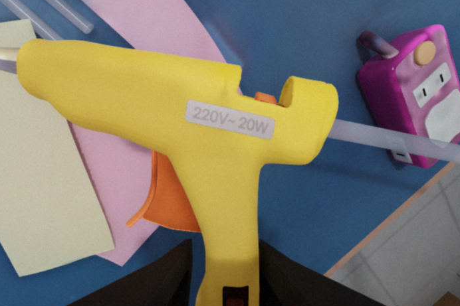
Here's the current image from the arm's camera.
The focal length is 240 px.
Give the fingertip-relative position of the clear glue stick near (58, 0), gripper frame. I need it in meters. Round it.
left: 0.09 meters, then up: 0.12 meters, then forward: 0.04 meters
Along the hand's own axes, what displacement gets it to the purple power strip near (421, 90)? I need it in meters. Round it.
right: 0.14 meters, then up: 0.08 meters, then forward: 0.08 meters
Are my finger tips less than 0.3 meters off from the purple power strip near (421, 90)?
yes
